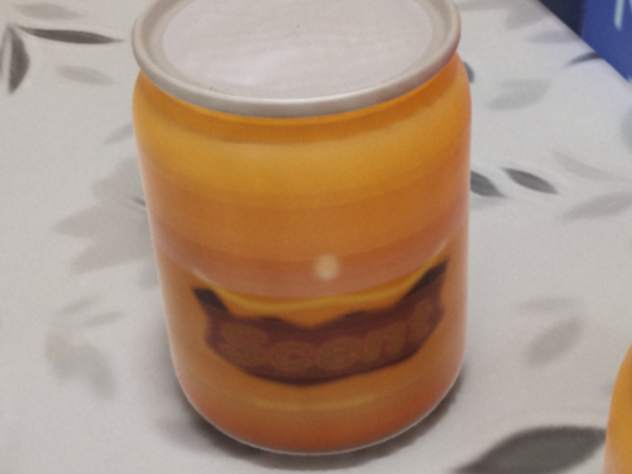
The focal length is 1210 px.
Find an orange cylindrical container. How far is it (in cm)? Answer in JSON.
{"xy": [266, 287], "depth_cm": 22.3}
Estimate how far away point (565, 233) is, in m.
0.32
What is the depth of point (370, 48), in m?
0.22
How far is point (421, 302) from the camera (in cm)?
23.8
